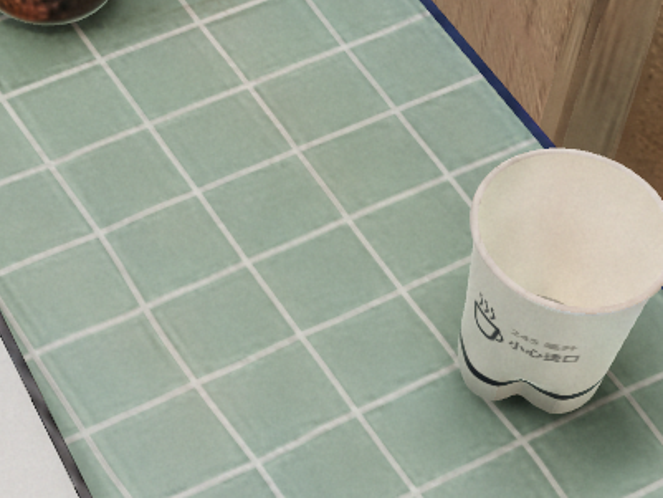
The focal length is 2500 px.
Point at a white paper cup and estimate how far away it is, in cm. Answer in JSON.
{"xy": [548, 250], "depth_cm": 92.4}
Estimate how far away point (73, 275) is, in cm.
94.1
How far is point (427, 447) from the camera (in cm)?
90.1
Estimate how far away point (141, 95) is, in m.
1.00
